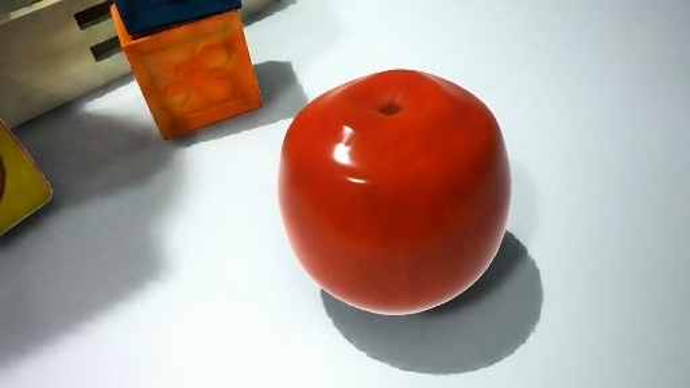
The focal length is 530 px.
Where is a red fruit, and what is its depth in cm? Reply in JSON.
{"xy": [371, 236], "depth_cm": 13.7}
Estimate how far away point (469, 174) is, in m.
0.14
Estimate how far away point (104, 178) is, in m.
0.26
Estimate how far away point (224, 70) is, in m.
0.26
